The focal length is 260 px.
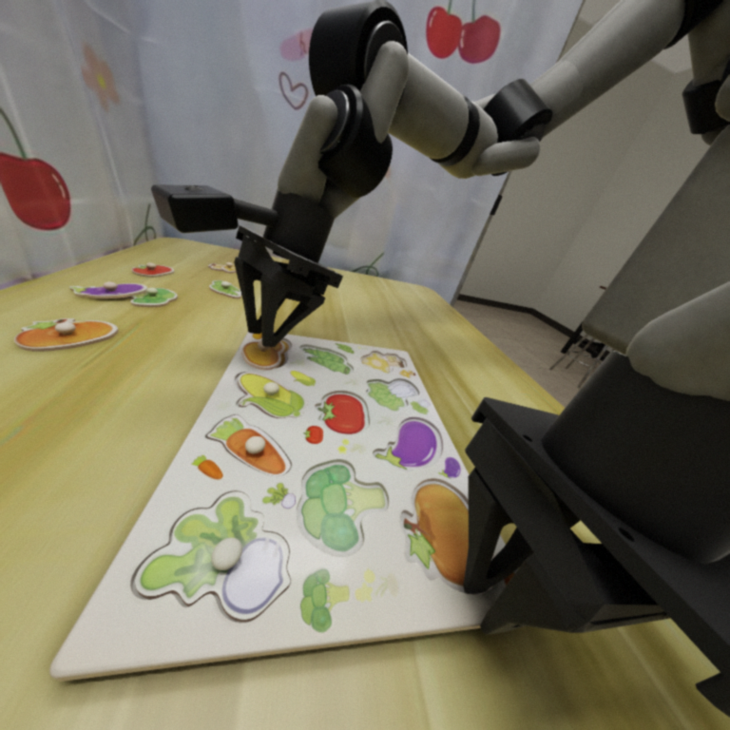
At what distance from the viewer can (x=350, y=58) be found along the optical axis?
184 mm

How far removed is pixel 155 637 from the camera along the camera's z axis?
0.11 m

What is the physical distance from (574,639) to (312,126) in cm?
37.1

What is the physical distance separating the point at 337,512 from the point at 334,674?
0.227ft

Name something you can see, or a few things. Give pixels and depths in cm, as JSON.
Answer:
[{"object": "white vegetable puzzle board", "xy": [394, 455], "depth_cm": 22.4}]

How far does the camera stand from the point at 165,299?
36.3 cm

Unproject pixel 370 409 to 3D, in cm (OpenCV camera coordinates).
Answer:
(0.5, 4.5, 26.4)

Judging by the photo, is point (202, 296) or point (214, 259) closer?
point (202, 296)

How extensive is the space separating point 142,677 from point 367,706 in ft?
0.31

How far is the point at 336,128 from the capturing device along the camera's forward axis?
19.0cm

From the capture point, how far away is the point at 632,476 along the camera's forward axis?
80 mm

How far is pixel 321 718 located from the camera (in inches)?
4.26

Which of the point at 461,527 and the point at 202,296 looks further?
the point at 202,296

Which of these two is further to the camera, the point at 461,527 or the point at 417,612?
the point at 461,527

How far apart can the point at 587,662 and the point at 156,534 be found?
0.804 ft

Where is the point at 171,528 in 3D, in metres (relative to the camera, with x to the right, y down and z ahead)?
(-0.106, 0.089, 0.142)

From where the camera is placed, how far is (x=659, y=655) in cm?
15.3

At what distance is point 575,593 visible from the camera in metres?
0.08
